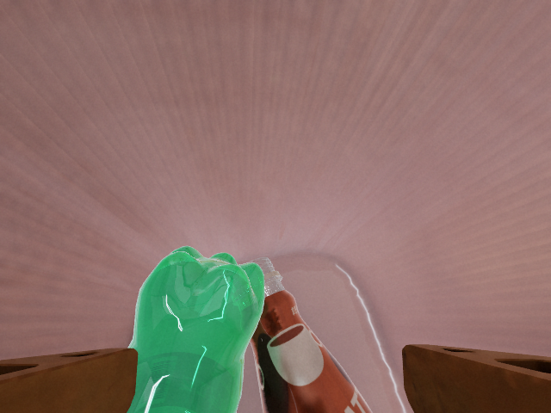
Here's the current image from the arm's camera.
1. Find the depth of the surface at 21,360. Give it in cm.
~4.1 cm
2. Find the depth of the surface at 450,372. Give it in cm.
~4.1 cm
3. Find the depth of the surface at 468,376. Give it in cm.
~3.7 cm
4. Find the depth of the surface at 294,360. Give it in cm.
~10.7 cm
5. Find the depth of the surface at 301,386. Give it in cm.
~9.9 cm
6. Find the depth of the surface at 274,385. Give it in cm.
~10.4 cm
